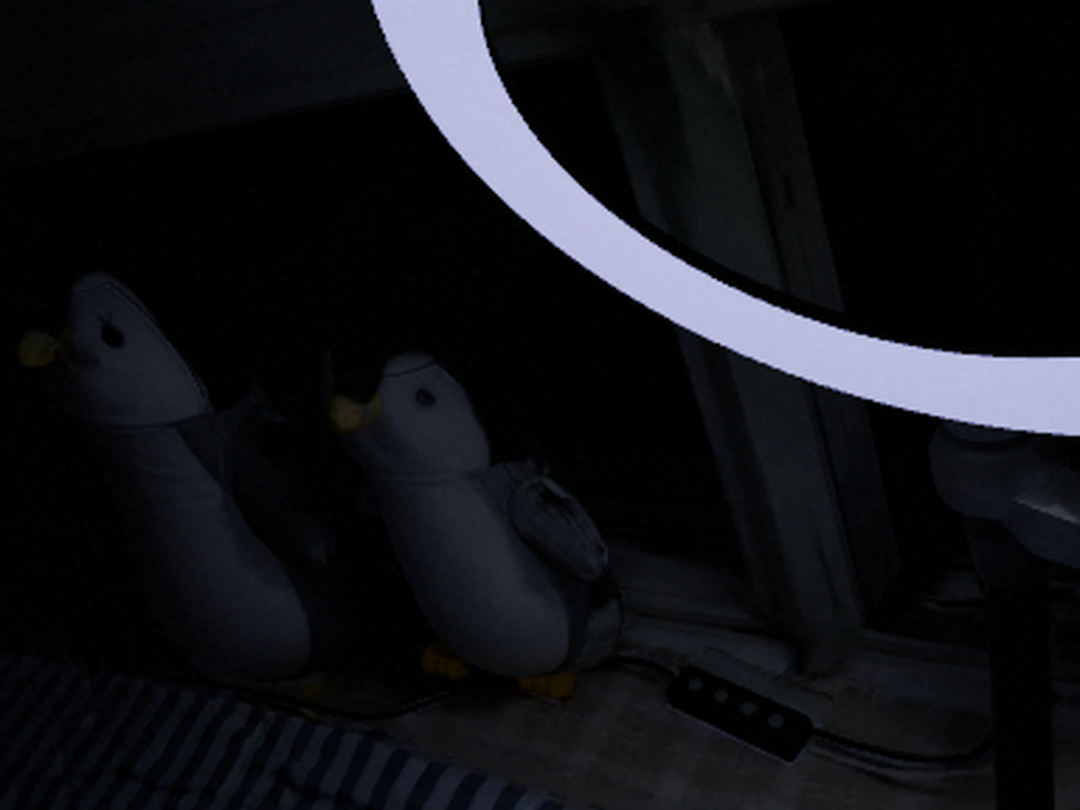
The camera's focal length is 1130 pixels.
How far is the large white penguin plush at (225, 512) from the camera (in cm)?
64.7
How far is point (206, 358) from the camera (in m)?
0.59
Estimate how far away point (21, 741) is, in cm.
70.8
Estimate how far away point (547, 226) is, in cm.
37.1
